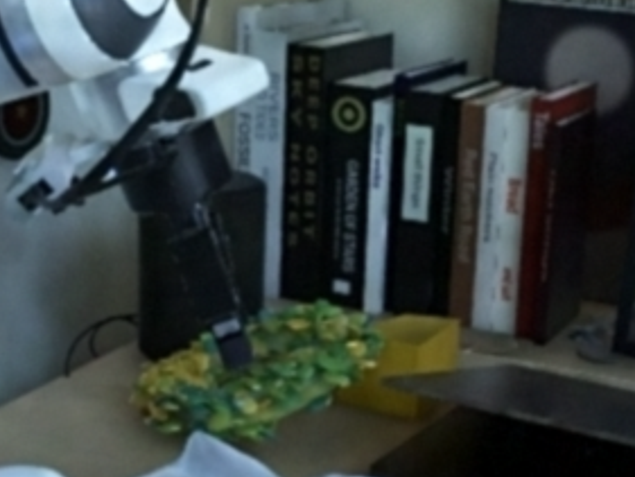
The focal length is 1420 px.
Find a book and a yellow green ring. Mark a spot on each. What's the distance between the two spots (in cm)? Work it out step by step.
Book: pixel (319, 59), depth: about 128.0 cm
Yellow green ring: pixel (188, 403), depth: about 102.6 cm
Gap across the image: about 28.6 cm
Depth gap = 128.0 - 102.6 = 25.4 cm
Distance = sqrt(gap across the image^2 + depth gap^2) = sqrt(28.6^2 + 25.4^2) = 38.3 cm
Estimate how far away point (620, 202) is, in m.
1.39
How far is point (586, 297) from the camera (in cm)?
141.5
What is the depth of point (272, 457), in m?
1.04
